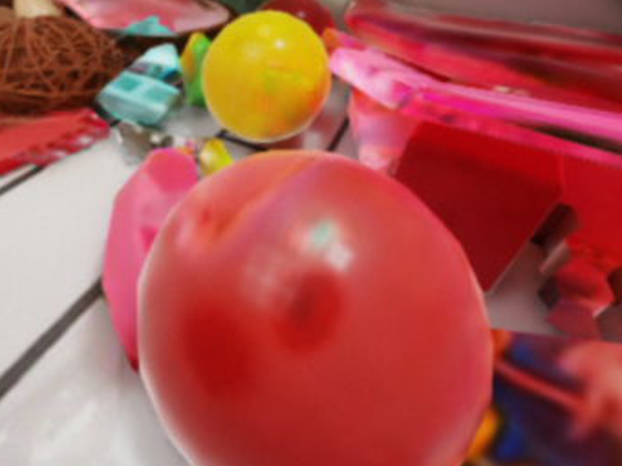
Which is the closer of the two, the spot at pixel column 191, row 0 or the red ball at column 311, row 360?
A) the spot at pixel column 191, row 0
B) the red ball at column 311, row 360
B
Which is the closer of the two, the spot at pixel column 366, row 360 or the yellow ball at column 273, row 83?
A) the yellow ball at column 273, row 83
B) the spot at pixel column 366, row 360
B
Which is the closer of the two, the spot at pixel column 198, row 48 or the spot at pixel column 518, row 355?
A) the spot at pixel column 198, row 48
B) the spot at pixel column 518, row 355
B
